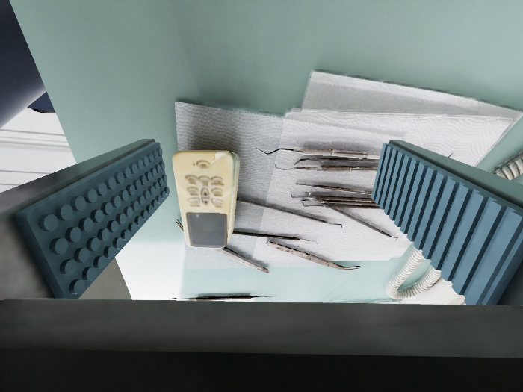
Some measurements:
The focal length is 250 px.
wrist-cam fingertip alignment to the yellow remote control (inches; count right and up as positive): -2.2, -2.0
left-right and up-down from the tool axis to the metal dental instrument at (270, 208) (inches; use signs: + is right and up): 0.1, -3.5
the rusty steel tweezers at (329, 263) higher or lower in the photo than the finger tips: lower
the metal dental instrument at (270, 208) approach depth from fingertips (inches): 5.3
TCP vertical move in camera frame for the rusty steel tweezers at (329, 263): down
